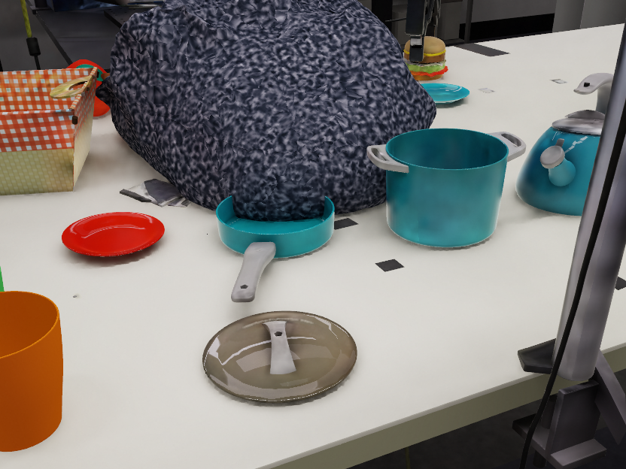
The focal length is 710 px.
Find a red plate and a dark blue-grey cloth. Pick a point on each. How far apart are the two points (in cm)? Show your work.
Red plate: at (116, 229), depth ≈ 69.8 cm
Dark blue-grey cloth: at (239, 93), depth ≈ 70.4 cm
Difference in the image plane ≈ 18.3 cm
Depth difference = 70.4 − 69.8 = 0.6 cm
Straight-line distance = √(difference in the image plane² + depth difference²) = √(18.3² + 0.6²) = 18.3 cm
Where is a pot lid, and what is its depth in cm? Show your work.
Position in the image: (285, 370)
Edge pixels: (202, 361), (357, 352)
Apparent size = √((357 − 202)² + (361 − 352)²) = 155 px
Physical size ≈ 11.2 cm
Distance from the camera = focal length × physical size / apparent size = 710 × 11.2 / 155 = 51.3 cm
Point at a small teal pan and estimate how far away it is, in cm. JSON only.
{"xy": [254, 234], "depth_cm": 63.3}
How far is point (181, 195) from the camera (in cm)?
77.4
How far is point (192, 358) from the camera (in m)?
0.520
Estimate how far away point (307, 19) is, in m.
0.748
